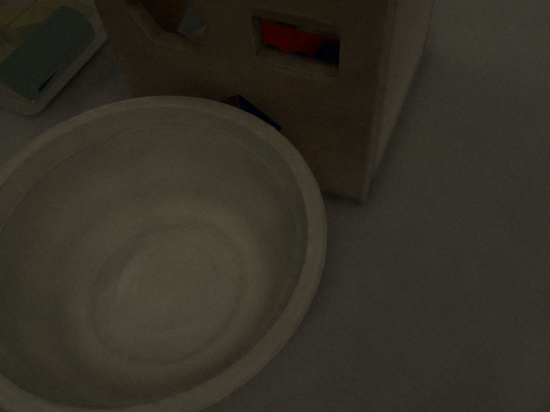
What's the camera depth reading for the white bowl at column 51, row 296? (in centimeters) Answer: 26.9 cm.
What's the depth to pixel column 311, row 258? (in centimeters) Answer: 21.8 cm.
How far is it from pixel column 454, row 387 over to the white bowl at column 51, row 296? (in centimeters) Answer: 19.2 cm.
Tell me: pixel column 468, row 125 or pixel column 12, row 183, which is nearer the camera? Answer: Pixel column 12, row 183.
depth from camera for pixel column 54, row 297
(in centimeters) Answer: 27.0 cm.
Estimate how far from the lens pixel column 124, row 187 is. (in centimeters) Answer: 29.3 cm.
